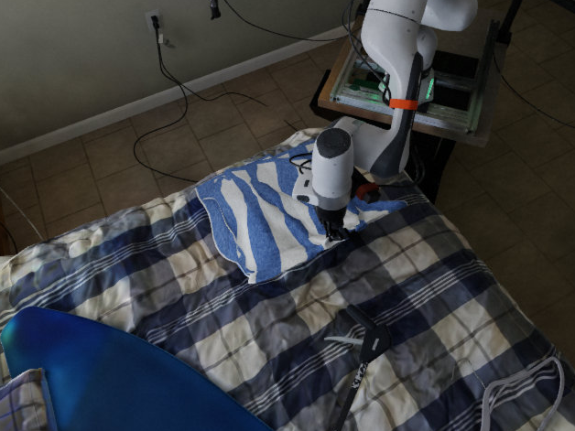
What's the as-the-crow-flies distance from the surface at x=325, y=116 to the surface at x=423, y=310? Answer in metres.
It comes to 0.81 meters.
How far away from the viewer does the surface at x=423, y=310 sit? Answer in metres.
Looks like 1.19 meters.
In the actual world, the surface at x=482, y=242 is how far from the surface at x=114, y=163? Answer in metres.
approx 1.97 meters
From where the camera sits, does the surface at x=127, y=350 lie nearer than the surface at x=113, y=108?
yes
